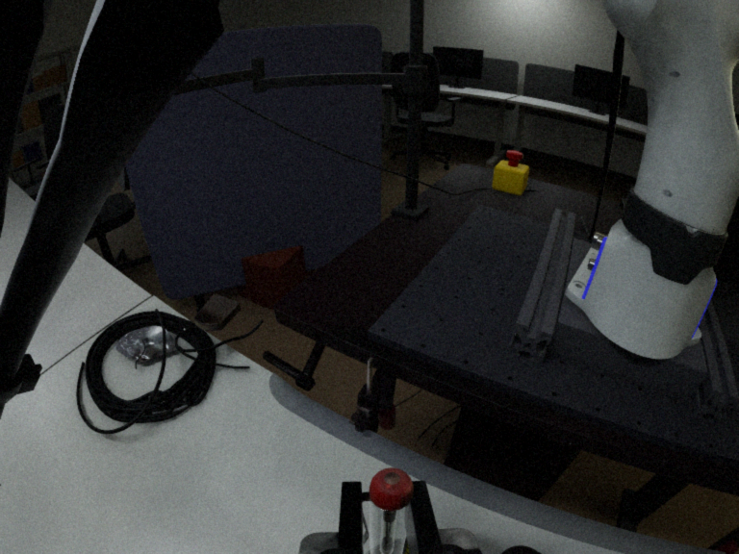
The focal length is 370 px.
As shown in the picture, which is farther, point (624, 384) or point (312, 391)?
point (312, 391)

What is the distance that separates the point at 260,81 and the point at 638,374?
0.708m

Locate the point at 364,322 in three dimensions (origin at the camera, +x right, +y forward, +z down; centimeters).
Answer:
(-0.6, 44.8, 5.5)

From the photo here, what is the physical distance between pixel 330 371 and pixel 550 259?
1.084m

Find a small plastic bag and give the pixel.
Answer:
(132, 342)

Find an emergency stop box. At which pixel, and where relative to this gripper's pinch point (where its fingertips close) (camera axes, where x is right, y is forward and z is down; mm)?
(510, 180), offset (313, 659, -304)

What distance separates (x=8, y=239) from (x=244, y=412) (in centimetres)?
122.2

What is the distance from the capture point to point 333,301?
0.482m

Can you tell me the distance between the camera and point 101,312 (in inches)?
22.28

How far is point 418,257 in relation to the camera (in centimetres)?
57.2

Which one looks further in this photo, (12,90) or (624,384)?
(624,384)

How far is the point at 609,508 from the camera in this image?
85.4 centimetres

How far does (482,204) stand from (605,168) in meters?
0.327

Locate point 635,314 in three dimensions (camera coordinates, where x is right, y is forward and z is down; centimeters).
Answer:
(26.3, 30.3, 3.7)

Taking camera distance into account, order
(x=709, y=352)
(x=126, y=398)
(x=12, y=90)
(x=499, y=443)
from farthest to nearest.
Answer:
1. (x=499, y=443)
2. (x=126, y=398)
3. (x=709, y=352)
4. (x=12, y=90)

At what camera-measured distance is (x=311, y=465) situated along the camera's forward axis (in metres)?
0.361

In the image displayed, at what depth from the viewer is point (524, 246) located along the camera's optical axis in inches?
22.67

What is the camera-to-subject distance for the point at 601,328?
337 millimetres

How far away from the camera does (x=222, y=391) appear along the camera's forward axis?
44.1cm
